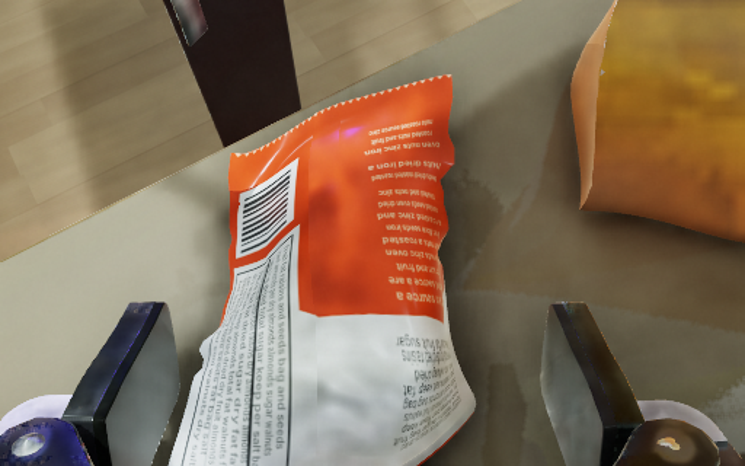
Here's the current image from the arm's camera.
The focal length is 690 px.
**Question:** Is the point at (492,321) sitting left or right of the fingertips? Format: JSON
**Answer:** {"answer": "right"}

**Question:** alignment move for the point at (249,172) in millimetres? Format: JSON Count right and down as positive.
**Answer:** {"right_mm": -26, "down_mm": -23}

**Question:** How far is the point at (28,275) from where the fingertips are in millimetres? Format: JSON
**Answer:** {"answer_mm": 89}

